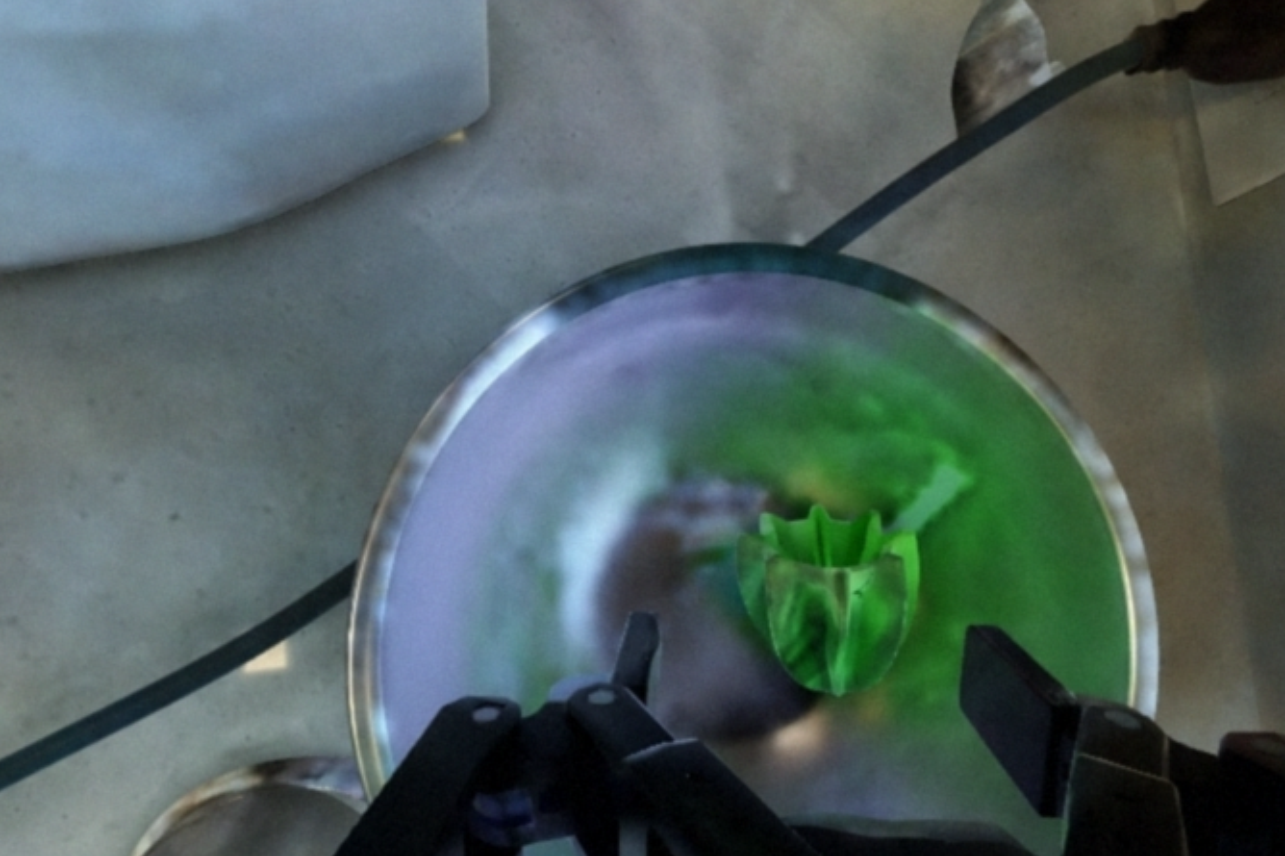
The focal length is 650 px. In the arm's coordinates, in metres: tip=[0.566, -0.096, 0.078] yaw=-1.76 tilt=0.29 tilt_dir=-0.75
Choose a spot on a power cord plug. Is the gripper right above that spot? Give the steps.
Power cord plug: at (1278, 16)
Spot straight below the gripper: (748, 603)
Offset right in the image ~ 0.152 m
Offset up in the image ~ 0.191 m
Image right, in the arm's axes = (cos(yaw), sin(yaw)) = (cos(-1.76), sin(-1.76)) = (-0.188, -0.982)
Image up, in the arm's axes = (-sin(yaw), cos(yaw)) = (0.982, -0.188)
Move = offset right * image right + offset up * image up = 0.152 * (-0.188, -0.982) + 0.191 * (0.982, -0.188) = (0.159, -0.185) m
New position = tip + move = (0.566, -0.096) + (0.159, -0.185) = (0.725, -0.281) m
Distance to move = sqrt(0.159**2 + (-0.185)**2) = 0.244 m
Lined up (within 0.02 m)? 0.244 >= 0.02, so no
